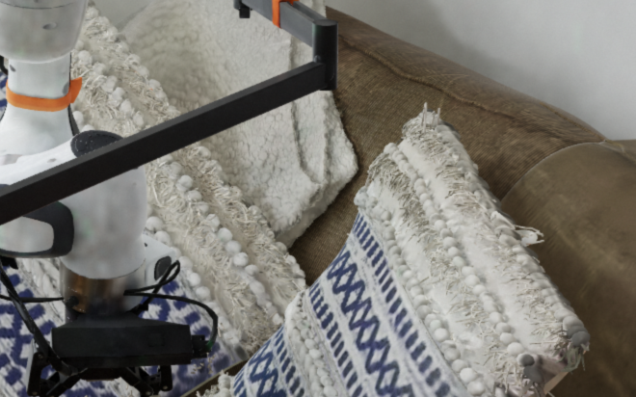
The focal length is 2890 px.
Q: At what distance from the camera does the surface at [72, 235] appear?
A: 2.87 metres
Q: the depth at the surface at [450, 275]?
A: 2.82 metres
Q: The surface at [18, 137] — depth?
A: 2.92 metres
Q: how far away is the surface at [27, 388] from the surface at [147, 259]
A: 0.19 metres
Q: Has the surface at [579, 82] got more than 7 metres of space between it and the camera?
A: no
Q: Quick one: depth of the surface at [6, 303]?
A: 3.17 metres
